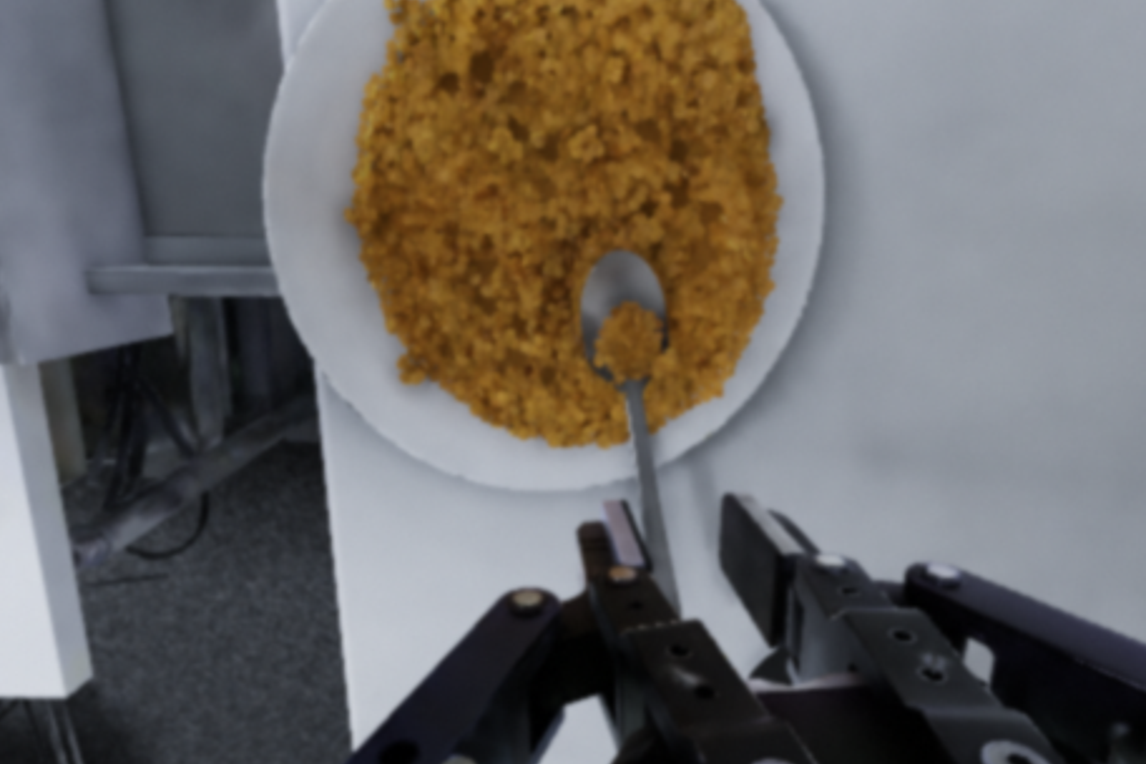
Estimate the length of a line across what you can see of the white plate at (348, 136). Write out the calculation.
Real size ≈ 18.7 cm
Edges: (264, 191), (823, 191)
Size in pixels = 823 − 264 = 559 px
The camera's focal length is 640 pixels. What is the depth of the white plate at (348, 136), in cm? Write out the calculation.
Depth = focal length × real size ÷ size in pixels = 640 × 18.7 ÷ 559 = 21.4 cm
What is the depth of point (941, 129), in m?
0.232
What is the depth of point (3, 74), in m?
0.299
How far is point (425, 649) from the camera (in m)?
0.283
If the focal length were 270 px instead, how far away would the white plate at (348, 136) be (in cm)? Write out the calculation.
Depth = focal length × real size ÷ size in pixels = 270 × 18.7 ÷ 559 = 9.0 cm
